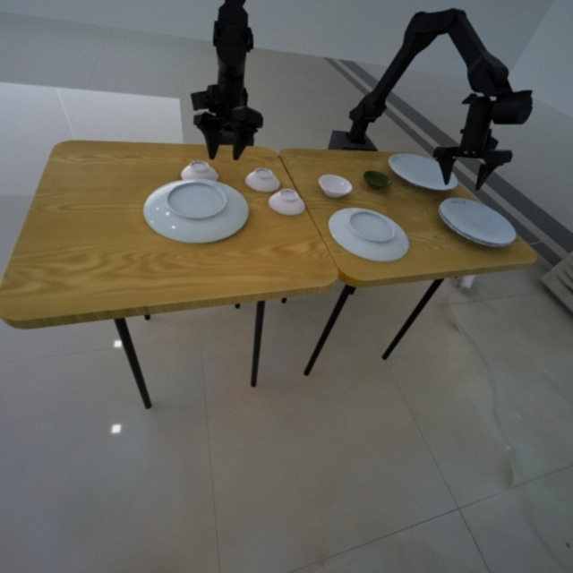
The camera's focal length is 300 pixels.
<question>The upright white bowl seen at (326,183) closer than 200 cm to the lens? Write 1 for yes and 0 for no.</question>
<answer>1</answer>
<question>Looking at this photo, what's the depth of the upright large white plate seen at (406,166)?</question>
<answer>Maybe 103.0 cm.</answer>
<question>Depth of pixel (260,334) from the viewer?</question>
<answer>The camera is 91.0 cm from pixel (260,334).</answer>
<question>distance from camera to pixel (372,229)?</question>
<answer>Roughly 73.7 cm from the viewpoint.</answer>
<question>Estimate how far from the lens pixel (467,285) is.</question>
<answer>174.0 cm, roughly.</answer>
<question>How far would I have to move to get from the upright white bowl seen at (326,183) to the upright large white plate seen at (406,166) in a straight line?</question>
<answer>Close to 36.3 cm.</answer>
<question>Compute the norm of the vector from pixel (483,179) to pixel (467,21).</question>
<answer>Around 37.7 cm, point to point.</answer>
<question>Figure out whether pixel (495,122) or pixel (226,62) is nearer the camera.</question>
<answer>Pixel (226,62), I think.</answer>
